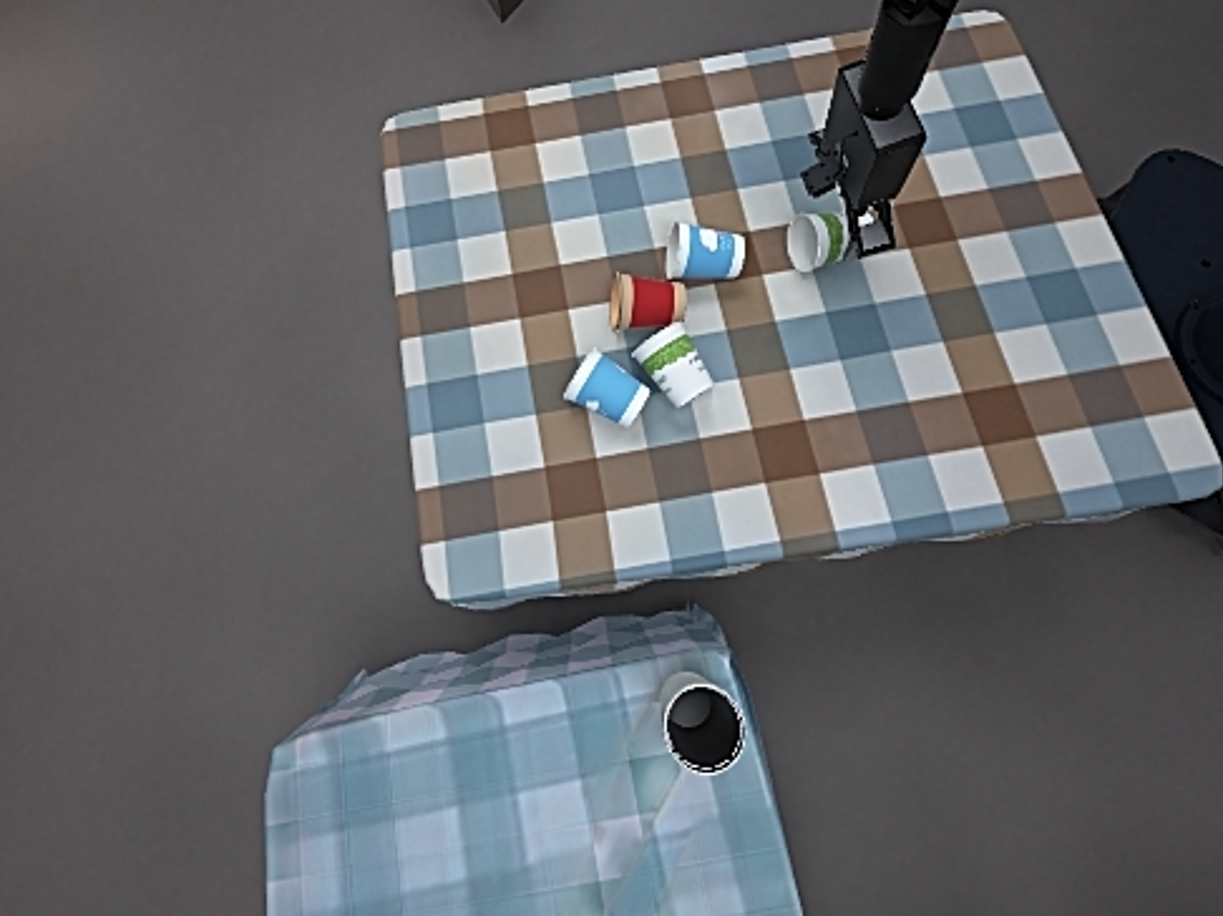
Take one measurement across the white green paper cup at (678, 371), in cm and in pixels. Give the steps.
True size ≈ 8.4 cm
Endpoints: (654, 334), (696, 397)
Size in the image = sqrt((696 - 654)^2 + (397 - 334)^2) = 76 px
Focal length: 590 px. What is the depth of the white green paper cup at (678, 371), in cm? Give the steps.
Depth = focal length * true size / size in the image = 590 * 8.4 / 76 = 65.2 cm
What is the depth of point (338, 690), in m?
1.05
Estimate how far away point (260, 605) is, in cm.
110.0
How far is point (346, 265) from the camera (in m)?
1.28
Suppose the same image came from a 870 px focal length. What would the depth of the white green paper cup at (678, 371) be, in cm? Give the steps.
Depth = focal length * true size / size in the image = 870 * 8.4 / 76 = 96.2 cm
